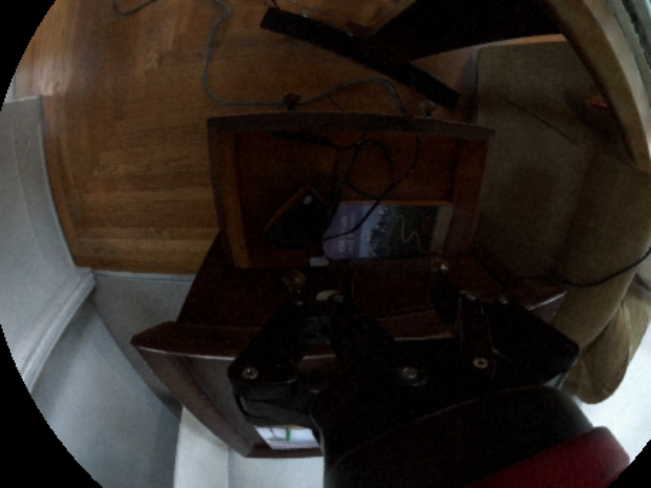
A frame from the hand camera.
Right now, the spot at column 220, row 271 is 24 centimetres from the gripper tips.
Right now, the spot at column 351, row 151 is 24 centimetres from the gripper tips.
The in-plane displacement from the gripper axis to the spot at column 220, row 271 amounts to 20 centimetres left and 5 centimetres down.
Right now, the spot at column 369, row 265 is 18 centimetres from the gripper tips.
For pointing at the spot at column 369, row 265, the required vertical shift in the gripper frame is down.
